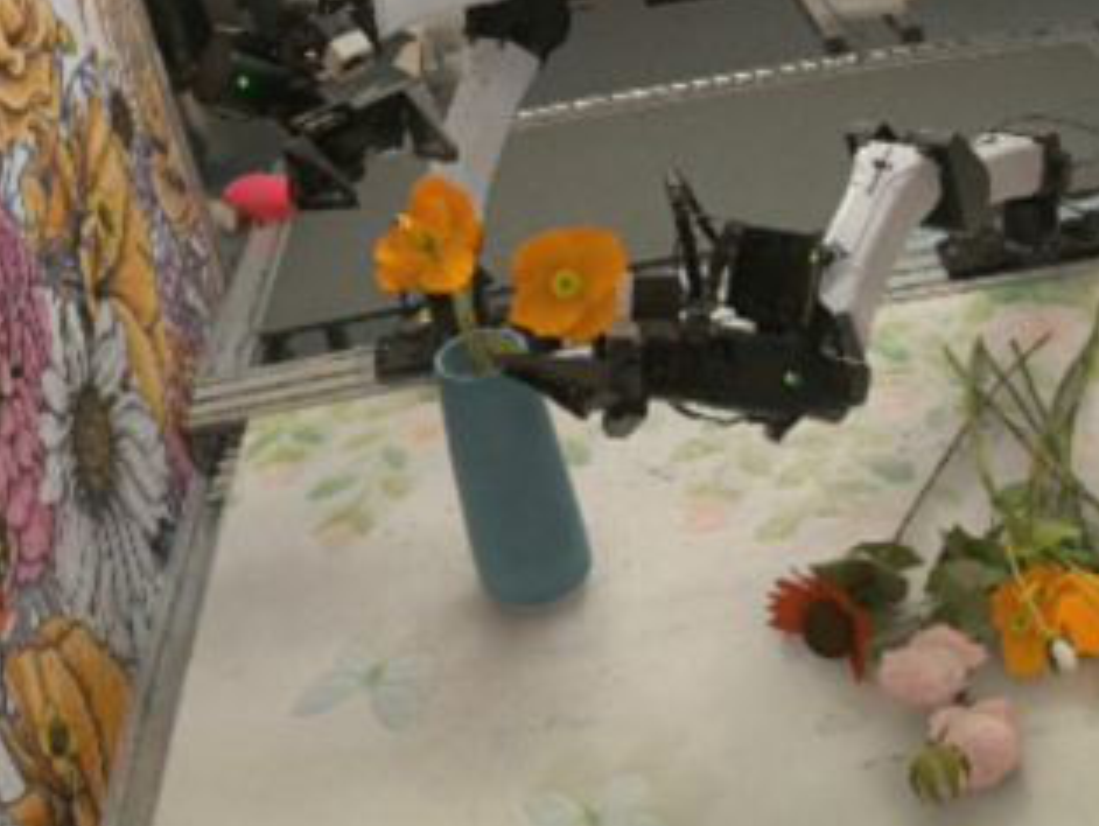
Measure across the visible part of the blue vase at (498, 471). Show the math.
Physical size ~ 8.4 cm
Edge pixels: (455, 482), (563, 455)
Size in pixels = sqrt((563 - 455)**2 + (482 - 455)**2) = 111 px
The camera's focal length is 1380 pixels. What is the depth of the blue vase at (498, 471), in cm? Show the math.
Distance = focal length * physical size / size in pixels = 1380 * 8.4 / 111 = 104.4 cm
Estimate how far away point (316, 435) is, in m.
1.355
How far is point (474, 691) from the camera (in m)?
1.033
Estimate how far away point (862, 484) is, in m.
1.156
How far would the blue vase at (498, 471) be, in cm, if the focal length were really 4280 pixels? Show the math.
Distance = focal length * physical size / size in pixels = 4280 * 8.4 / 111 = 323.9 cm
